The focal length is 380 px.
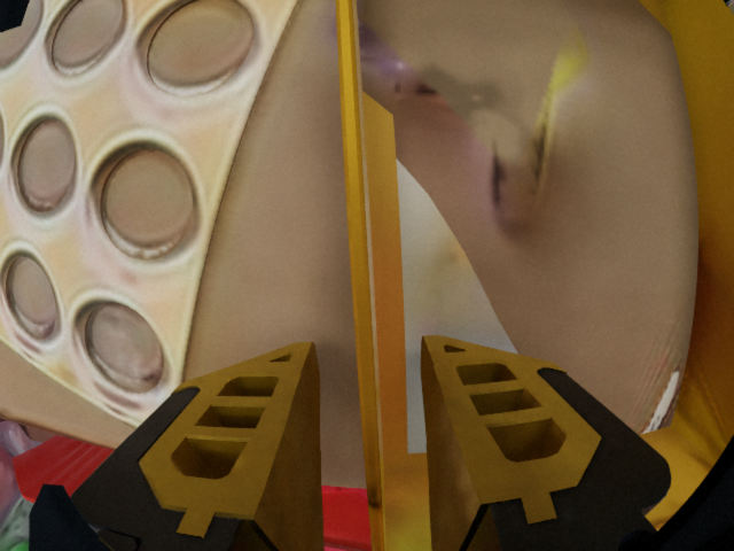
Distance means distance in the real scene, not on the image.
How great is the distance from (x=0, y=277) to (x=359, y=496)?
0.234 m

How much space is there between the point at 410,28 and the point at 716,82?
10.4 centimetres

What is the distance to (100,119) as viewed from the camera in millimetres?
98

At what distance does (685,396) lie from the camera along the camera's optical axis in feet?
0.341

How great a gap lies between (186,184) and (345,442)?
9.8 cm

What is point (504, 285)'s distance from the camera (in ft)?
0.344

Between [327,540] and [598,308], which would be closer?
[598,308]

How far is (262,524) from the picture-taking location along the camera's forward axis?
3.7 centimetres

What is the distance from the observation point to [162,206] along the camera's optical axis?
10.6cm

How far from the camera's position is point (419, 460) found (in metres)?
0.115

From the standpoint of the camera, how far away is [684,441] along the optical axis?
0.099m

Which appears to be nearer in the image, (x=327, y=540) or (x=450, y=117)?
(x=450, y=117)

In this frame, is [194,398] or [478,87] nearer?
[194,398]

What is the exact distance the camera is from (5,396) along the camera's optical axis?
13.1cm

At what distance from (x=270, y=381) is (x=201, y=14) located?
0.112m

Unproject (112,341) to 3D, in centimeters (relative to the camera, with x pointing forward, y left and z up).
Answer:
(11.8, 9.5, -2.5)

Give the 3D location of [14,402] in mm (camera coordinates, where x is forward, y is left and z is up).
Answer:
(131, 187, -67)
